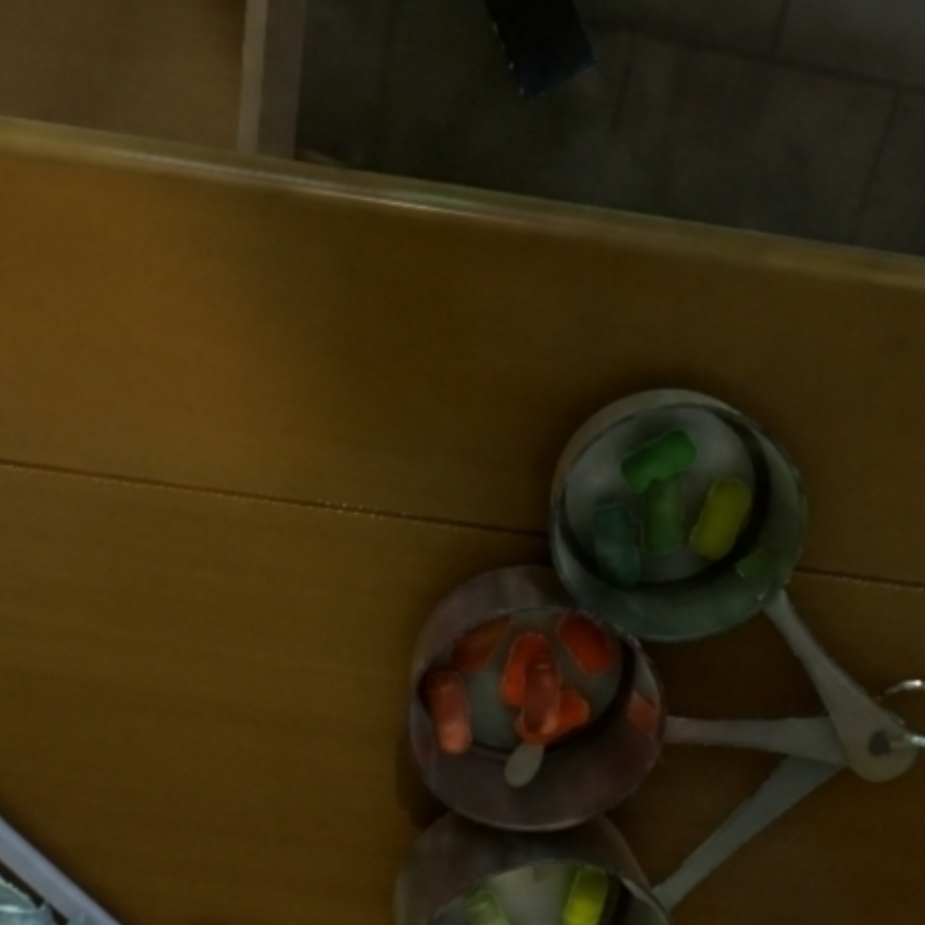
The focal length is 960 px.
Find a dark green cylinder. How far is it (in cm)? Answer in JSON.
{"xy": [623, 562], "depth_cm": 26.5}
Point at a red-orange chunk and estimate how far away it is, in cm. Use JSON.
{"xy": [572, 631], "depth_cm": 27.6}
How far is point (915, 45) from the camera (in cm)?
101.1
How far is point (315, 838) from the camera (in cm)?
31.4
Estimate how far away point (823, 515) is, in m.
0.273
